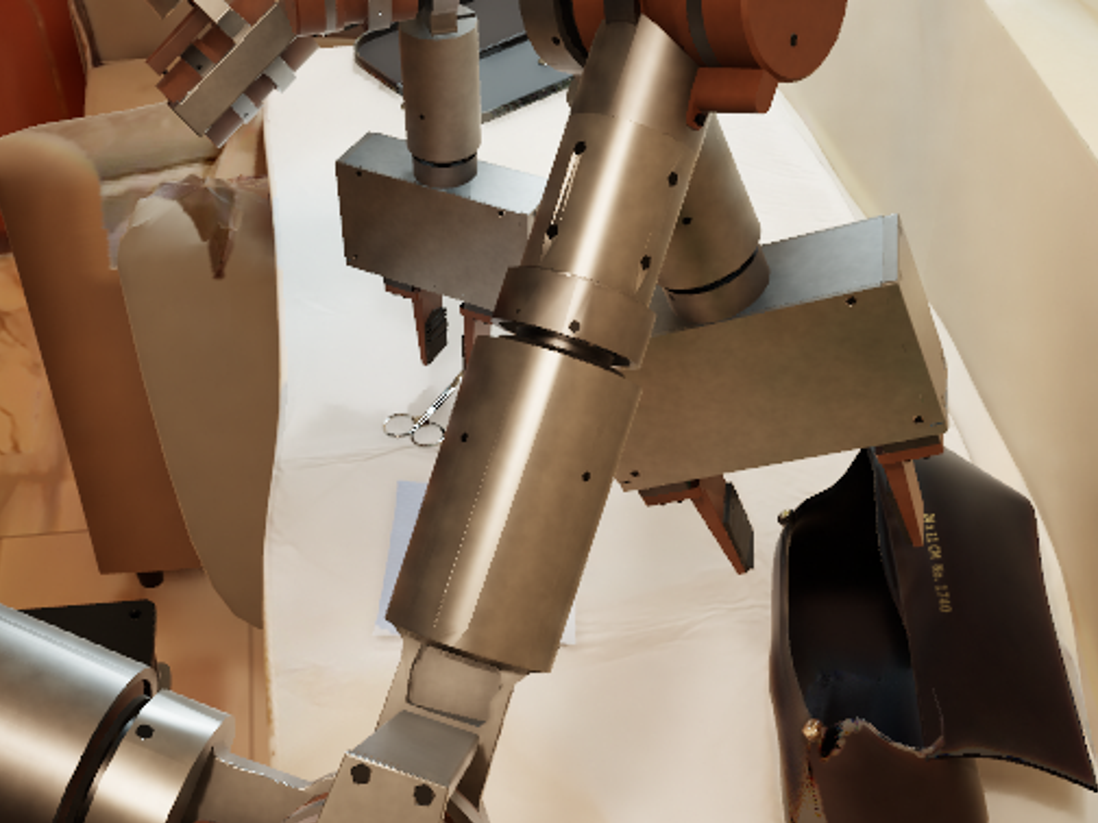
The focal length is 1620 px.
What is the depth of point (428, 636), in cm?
51.0
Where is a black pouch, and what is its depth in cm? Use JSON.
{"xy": [959, 658], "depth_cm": 80.6}
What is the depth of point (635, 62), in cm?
51.6
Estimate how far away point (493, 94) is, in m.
1.460
